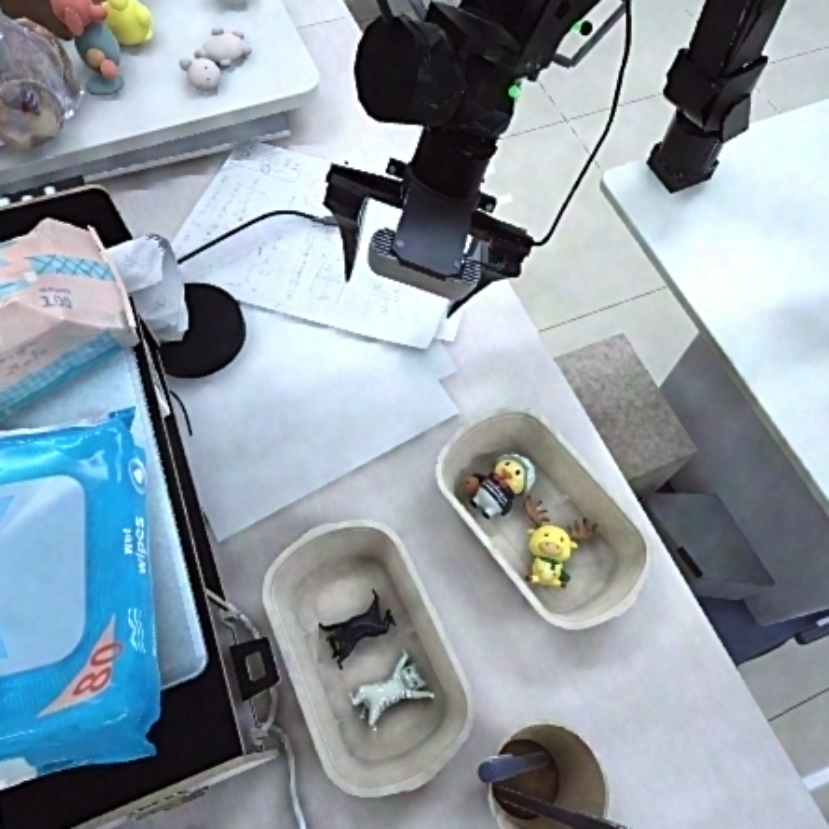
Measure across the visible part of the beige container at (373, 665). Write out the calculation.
True size: about 19.4 cm
Opposite edges: (321, 525), (419, 786)
Apparent size = sqrt((419 - 321)^2 + (786 - 525)^2) = 279 px
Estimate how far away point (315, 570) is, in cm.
54.3
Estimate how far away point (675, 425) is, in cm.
102.6
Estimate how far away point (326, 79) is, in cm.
80.8
